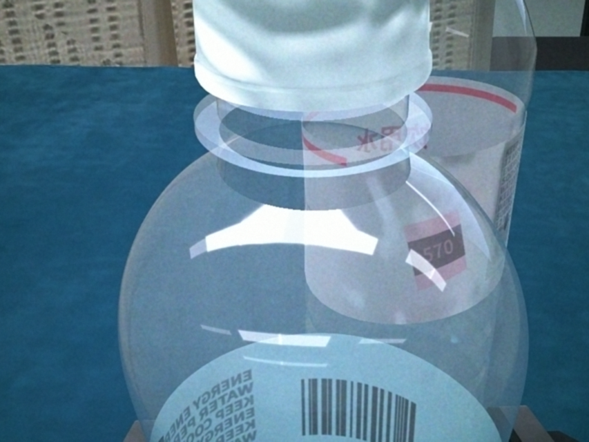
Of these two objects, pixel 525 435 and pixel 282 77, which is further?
pixel 525 435

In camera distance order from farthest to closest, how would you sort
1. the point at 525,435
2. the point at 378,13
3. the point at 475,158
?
1. the point at 475,158
2. the point at 525,435
3. the point at 378,13

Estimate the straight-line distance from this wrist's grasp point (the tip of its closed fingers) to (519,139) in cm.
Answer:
12.0

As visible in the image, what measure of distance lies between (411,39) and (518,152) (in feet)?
0.48

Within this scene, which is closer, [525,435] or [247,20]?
[247,20]

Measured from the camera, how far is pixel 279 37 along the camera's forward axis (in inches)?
3.42

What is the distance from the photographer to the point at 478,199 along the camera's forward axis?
8.74 inches

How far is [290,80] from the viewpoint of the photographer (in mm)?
89

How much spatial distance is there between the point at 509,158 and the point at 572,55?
1415 millimetres

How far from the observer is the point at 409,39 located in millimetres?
91

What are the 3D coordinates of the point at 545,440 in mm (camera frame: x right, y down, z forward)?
(40, 35, 129)

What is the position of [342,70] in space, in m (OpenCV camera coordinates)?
(0.005, -0.017, 0.088)

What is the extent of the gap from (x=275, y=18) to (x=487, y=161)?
142 millimetres

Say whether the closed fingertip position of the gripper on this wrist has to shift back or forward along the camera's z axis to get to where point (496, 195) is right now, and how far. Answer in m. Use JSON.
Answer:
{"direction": "forward", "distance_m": 0.078}

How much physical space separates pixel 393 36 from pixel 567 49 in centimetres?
158.9

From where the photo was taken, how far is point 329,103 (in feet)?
0.29

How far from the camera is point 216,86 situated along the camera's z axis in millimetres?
94

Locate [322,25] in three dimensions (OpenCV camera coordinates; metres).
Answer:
(0.003, -0.021, 0.086)

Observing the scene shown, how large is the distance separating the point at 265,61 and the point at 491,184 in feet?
0.48

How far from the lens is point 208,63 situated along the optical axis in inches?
3.74

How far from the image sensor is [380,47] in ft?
0.29

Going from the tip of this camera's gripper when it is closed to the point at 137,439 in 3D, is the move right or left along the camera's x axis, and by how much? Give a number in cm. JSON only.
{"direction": "left", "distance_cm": 3.4}

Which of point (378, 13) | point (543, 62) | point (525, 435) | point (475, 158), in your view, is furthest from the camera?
point (543, 62)

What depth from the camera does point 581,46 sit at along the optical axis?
156.9 centimetres

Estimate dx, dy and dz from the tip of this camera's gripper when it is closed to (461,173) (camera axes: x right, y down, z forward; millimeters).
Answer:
(38, -59, 67)
